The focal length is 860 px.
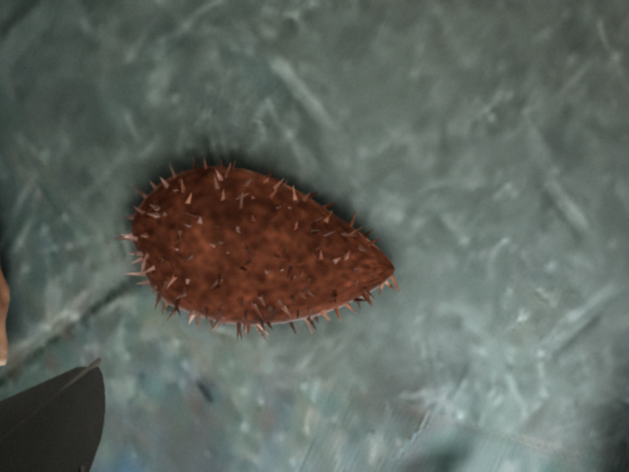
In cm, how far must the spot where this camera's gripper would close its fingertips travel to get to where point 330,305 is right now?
5.8

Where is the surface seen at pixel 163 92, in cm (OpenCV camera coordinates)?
(-2.4, -2.3, 13.8)

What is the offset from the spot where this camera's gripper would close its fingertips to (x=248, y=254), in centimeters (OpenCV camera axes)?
(-1.5, -1.1, 5.0)

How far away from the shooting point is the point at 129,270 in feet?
0.474

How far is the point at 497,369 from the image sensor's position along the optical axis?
0.508 ft

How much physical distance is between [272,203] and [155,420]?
1.79 inches

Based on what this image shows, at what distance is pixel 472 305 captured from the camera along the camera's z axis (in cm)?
15.2

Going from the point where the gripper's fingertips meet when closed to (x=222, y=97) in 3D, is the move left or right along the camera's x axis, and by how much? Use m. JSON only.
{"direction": "left", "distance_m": 0.020}

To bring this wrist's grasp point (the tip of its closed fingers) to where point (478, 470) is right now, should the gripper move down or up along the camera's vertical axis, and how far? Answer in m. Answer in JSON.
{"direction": "down", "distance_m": 0.030}

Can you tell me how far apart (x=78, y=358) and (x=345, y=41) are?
2.75 inches

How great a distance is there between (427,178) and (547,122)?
0.023 m

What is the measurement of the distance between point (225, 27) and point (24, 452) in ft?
0.292

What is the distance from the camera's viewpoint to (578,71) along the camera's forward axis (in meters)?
0.143

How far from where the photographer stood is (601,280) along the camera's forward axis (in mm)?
153

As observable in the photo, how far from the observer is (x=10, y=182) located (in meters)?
0.139

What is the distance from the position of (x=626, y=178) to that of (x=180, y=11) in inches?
3.18

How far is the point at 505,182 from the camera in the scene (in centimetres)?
14.7

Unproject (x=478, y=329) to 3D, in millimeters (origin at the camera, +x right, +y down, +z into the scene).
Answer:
(29, 17, 153)

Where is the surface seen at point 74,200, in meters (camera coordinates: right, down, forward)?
(-0.039, -0.006, 0.141)

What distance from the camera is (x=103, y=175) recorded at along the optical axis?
0.140m

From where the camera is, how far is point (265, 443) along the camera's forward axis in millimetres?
154

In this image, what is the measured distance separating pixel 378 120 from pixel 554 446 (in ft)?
0.230
